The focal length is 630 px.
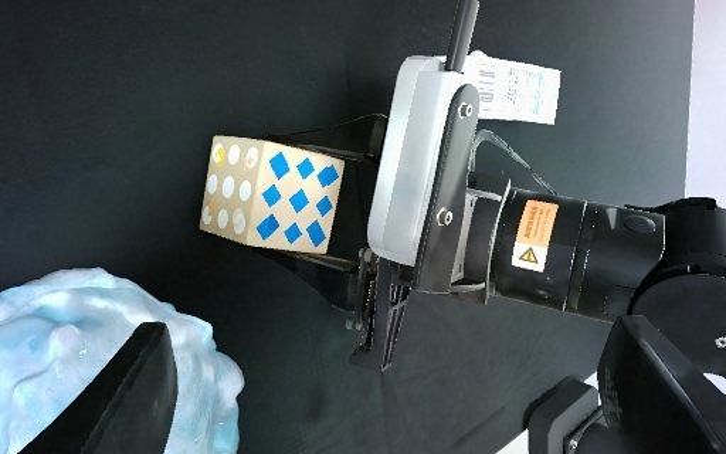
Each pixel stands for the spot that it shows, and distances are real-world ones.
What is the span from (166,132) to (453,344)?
318 mm

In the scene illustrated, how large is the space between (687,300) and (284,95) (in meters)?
0.255

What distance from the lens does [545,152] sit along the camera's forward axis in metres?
0.603

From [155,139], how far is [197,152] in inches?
1.04

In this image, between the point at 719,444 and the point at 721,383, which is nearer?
the point at 719,444

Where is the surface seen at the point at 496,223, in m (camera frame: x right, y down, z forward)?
(0.064, -0.002, 0.300)

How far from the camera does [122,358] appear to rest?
127mm

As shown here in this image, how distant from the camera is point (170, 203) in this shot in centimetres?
36.1

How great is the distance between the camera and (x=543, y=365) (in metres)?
0.666

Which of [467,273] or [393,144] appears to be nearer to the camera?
[393,144]

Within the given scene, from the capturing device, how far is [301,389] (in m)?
0.449

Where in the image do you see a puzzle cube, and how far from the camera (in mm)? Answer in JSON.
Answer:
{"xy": [238, 180], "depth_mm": 344}

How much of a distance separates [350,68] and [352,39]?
0.020m

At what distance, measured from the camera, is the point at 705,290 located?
0.266m

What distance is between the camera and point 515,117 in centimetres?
45.6

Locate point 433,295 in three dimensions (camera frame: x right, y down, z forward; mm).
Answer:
(59, 57, 528)

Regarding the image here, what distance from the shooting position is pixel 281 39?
391 mm

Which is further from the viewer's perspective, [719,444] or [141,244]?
[141,244]
